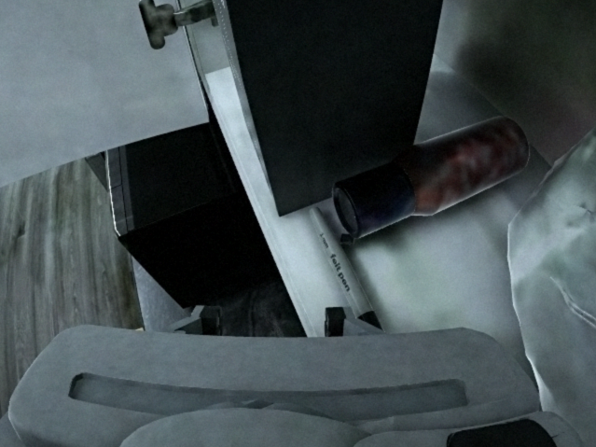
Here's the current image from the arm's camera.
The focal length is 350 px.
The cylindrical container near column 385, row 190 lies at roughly 21.8 cm from the camera.
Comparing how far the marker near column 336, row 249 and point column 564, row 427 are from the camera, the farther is the marker near column 336, row 249.
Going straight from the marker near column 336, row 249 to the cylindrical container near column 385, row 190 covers 5.1 cm.
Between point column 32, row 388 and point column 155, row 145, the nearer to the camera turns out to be point column 32, row 388.
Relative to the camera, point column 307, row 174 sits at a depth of 23.4 cm.
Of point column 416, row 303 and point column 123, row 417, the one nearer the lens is point column 123, row 417.
